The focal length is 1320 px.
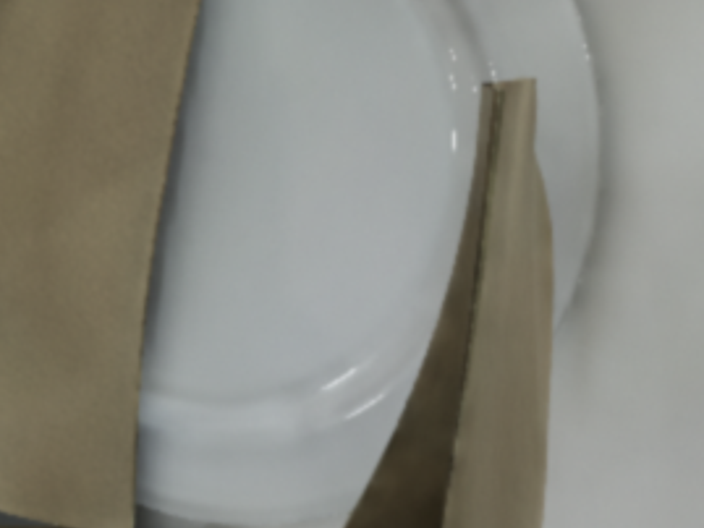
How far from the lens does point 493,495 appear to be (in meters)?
0.184

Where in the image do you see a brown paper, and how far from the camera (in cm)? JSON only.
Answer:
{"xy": [443, 492], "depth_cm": 10.3}

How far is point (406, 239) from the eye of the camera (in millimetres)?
308

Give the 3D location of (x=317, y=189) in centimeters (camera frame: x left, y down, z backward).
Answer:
(0.8, -1.8, -31.4)

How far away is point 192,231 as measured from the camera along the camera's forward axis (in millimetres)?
325

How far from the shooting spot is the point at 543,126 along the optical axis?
0.305m

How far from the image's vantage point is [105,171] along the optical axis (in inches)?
12.68

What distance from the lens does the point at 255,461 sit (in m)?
0.330

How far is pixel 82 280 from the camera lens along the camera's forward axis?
32.7cm

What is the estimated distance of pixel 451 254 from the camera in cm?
30.6

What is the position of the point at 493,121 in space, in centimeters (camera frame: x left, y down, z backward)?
(-1.1, -1.1, -10.1)
